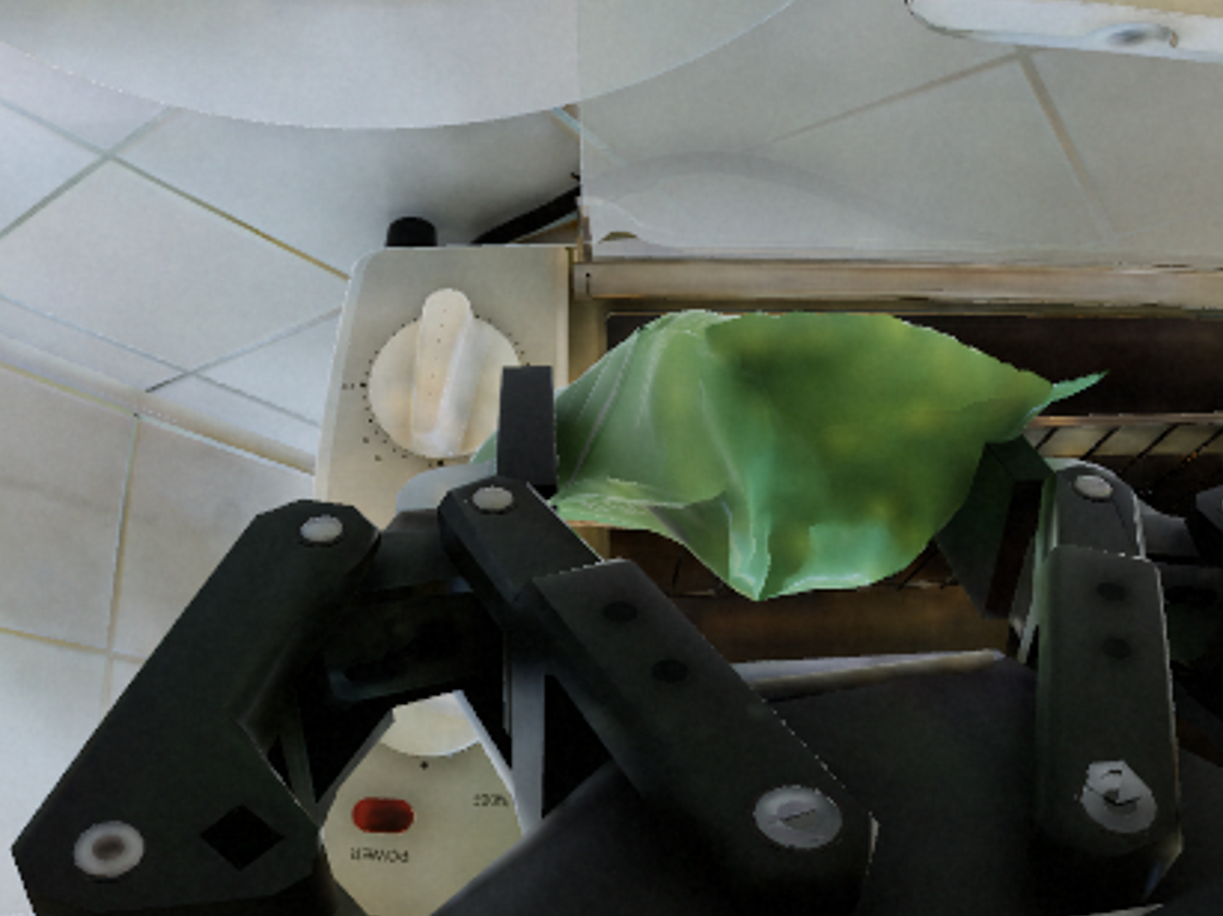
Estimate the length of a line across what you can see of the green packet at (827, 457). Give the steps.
True size ~ 3.6 cm
Opposite edges: (825, 588), (831, 312)
Size in pixels = sqrt((831 - 825)**2 + (588 - 312)**2) = 276 px
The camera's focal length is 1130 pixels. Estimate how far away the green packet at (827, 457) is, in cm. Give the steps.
Depth = focal length * true size / size in pixels = 1130 * 3.6 / 276 = 14.7 cm
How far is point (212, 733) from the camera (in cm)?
8.7
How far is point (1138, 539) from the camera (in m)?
0.111
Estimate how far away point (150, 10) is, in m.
0.223
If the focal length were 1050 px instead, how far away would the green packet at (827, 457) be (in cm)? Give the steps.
Depth = focal length * true size / size in pixels = 1050 * 3.6 / 276 = 13.7 cm
